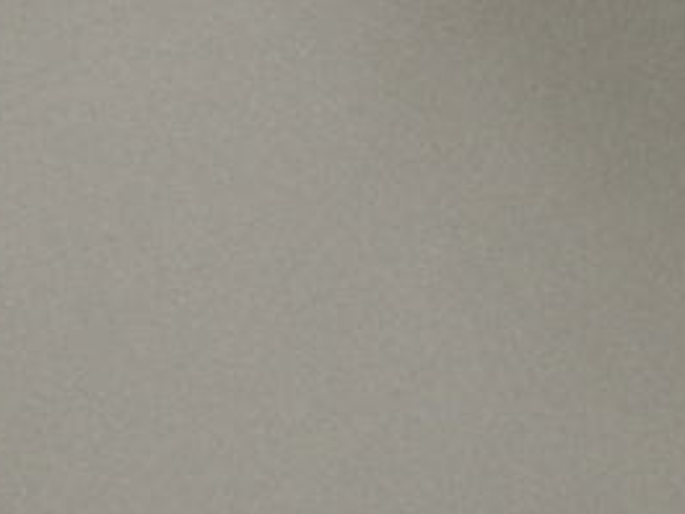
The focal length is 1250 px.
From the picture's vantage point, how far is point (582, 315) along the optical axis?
0.411 m

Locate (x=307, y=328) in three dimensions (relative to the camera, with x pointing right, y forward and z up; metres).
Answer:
(-0.012, 0.429, -0.024)

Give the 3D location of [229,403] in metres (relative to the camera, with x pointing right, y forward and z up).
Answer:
(-0.039, 0.431, -0.050)

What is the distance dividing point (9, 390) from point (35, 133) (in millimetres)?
95

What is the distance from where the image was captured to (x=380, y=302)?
16.75 inches

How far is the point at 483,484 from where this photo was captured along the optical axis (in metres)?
0.410

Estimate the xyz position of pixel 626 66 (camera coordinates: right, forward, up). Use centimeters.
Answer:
(9.4, 42.0, 6.4)

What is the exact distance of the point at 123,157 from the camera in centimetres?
45.3

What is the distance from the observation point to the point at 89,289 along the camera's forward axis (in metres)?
0.448

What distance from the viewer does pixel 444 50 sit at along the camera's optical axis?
1.424 ft

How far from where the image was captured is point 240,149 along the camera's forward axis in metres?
0.444

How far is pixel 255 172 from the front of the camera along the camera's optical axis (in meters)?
0.442

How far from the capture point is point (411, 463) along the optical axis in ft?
1.363
